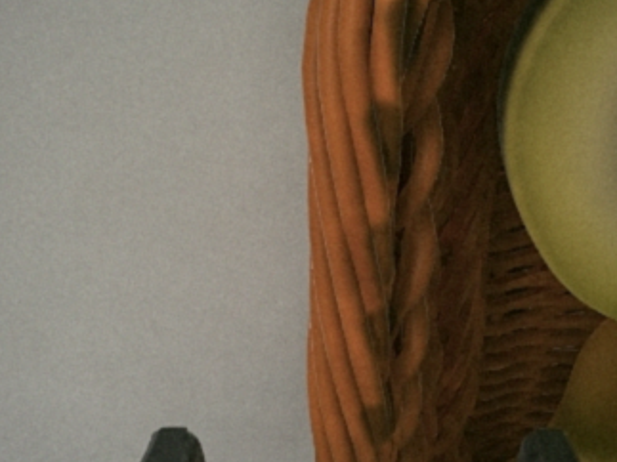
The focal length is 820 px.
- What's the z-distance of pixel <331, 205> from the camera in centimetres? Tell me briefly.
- 8 cm or so.
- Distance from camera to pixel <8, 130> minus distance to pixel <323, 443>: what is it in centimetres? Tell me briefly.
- Around 5 cm deeper.
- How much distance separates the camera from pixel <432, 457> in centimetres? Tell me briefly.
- Estimated at 17 cm.
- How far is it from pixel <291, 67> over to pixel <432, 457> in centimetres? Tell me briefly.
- It's about 8 cm.
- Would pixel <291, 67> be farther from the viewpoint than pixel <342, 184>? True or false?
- True.
